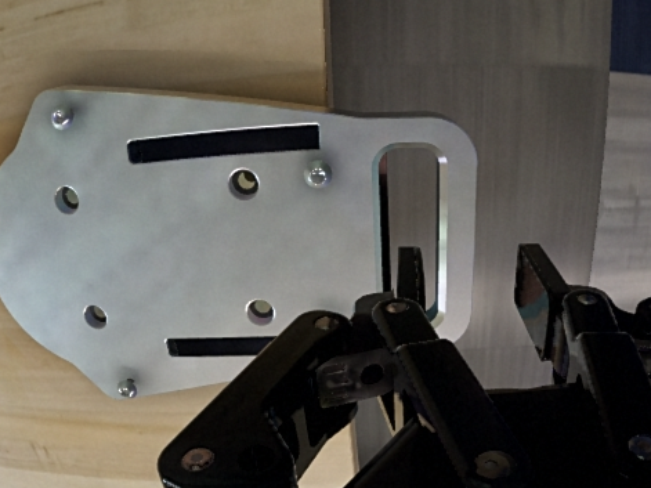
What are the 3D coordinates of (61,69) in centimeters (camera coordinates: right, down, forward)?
(-14.5, -9.5, 26.2)

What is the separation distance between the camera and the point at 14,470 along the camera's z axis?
15.00 inches

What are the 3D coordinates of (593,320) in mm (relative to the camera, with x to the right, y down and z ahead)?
(61, 17, 112)

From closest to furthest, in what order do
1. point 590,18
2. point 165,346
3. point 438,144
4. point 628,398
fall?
point 628,398 < point 438,144 < point 165,346 < point 590,18

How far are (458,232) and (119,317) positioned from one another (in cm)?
19.1

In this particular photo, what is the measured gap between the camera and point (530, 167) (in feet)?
3.25

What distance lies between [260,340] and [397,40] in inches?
30.70

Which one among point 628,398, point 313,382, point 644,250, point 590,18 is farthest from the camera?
point 644,250

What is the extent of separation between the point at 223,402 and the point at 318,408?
36mm

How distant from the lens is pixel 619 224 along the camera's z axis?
1.02 metres

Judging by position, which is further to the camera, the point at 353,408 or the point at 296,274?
the point at 296,274

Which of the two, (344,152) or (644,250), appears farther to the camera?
(644,250)

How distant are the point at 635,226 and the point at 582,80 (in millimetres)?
336

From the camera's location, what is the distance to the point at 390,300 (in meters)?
0.13

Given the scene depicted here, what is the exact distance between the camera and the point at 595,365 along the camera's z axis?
0.09 meters

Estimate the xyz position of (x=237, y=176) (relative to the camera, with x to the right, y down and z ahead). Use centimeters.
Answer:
(-4.4, -3.3, 26.5)

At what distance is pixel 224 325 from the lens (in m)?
0.29

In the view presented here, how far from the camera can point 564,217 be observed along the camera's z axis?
1.02 m

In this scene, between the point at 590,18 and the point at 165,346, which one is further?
the point at 590,18

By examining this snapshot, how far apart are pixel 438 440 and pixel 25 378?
0.36m

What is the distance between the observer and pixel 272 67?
0.842 feet

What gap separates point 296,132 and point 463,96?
30.94 inches

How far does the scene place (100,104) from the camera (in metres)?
0.25
